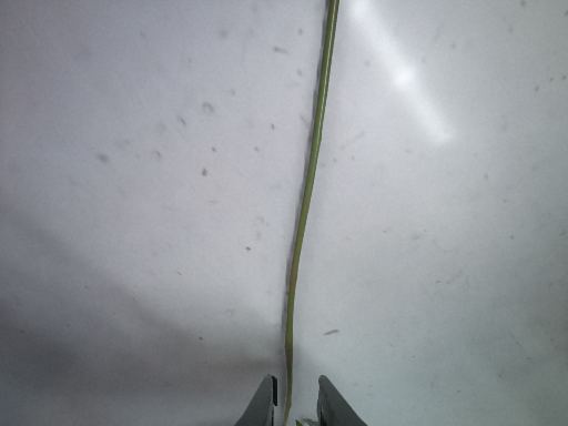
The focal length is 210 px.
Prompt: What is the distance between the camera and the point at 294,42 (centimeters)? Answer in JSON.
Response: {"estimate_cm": 7.4}

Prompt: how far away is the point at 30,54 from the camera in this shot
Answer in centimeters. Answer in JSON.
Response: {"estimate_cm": 7.5}

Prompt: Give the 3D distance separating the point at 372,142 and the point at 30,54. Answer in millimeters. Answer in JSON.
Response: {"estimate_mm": 129}

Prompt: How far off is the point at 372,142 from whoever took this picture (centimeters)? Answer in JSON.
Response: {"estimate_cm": 8.5}

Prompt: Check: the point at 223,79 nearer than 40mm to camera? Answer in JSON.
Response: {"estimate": false}

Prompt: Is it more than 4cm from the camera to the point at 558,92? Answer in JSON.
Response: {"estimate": true}

